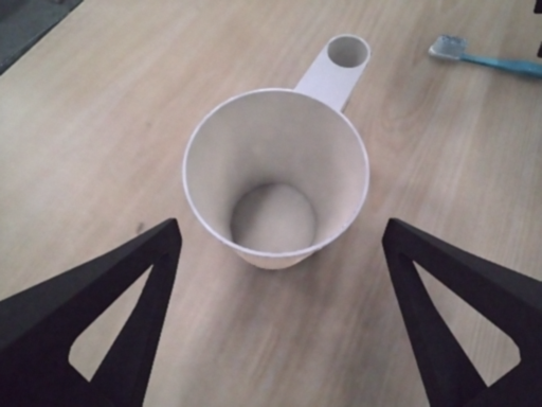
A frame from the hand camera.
From the fingertips, the distance to the blue toothbrush seen at 455,49 comes to 25.8 centimetres.
Compared with the jaws, the spot at 52,151 is off to the left.
With respect to the fingers, the spot at 85,172 is located on the left.
The left/right gap between the gripper fingers and the spot at 361,142 measures 3.2 centimetres right.
Distance from the fingertips to the white cup seen at 282,192: 9.0 centimetres.
